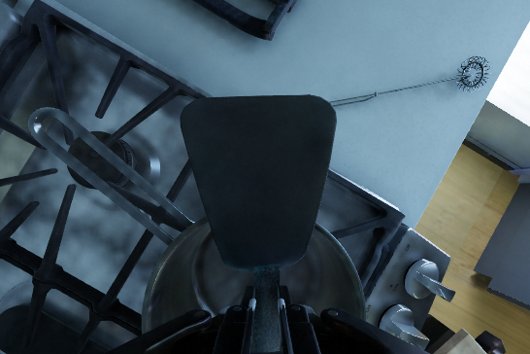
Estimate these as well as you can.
After a 6 cm push forward along its pointing axis, is the end effector still shy of the range knob at (x=419, y=277)? Answer: yep
Left or right: which way must the jaws travel to line up with the steel pot at (x=172, y=290)? Answer: left
By how much, and which way, is the range knob at (x=419, y=277) off to the side of the gripper (centimetres)? Roughly is fine. Answer: right: 19 cm
